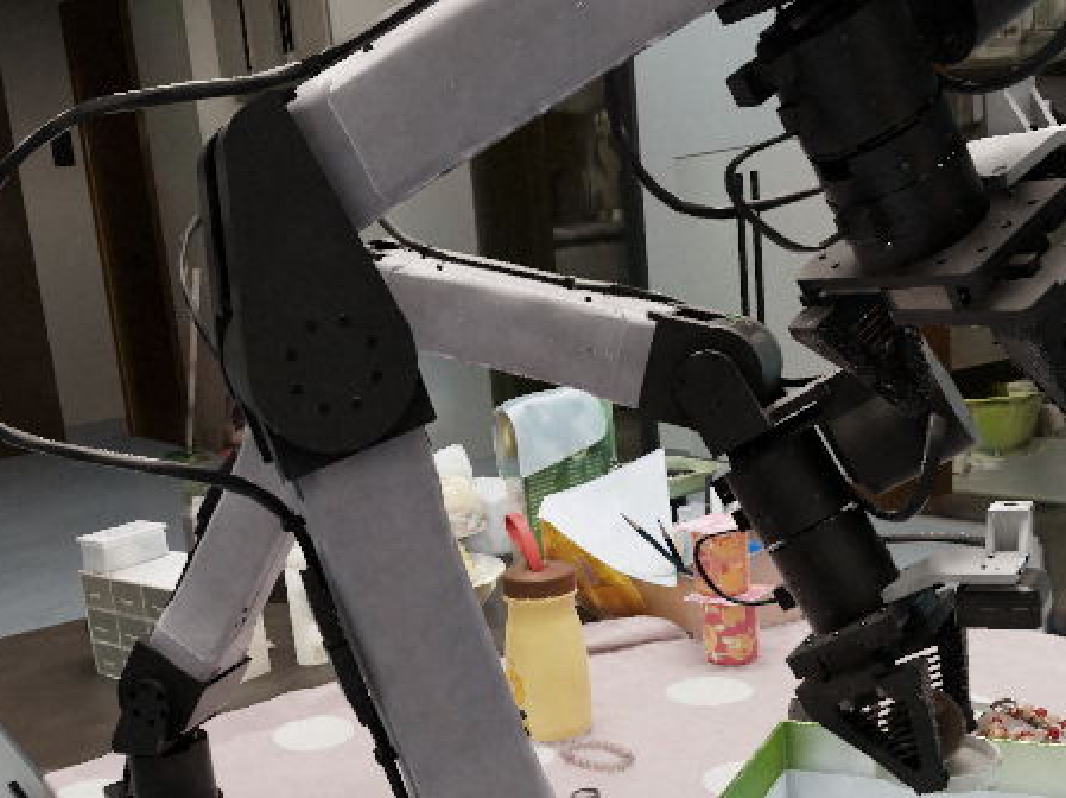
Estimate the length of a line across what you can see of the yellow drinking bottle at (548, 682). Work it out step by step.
True size ≈ 12.1 cm
Endpoints: (540, 599), (555, 740)
Size in pixels = sqrt((555 - 540)^2 + (740 - 599)^2) = 142 px
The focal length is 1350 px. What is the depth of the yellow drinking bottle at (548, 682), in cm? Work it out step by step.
Depth = focal length * true size / size in pixels = 1350 * 12.1 / 142 = 115.0 cm
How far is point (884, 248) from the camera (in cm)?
56.9
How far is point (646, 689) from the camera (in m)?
1.21
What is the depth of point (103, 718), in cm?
133.1
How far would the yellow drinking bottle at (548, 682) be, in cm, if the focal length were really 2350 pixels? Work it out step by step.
Depth = focal length * true size / size in pixels = 2350 * 12.1 / 142 = 200.2 cm
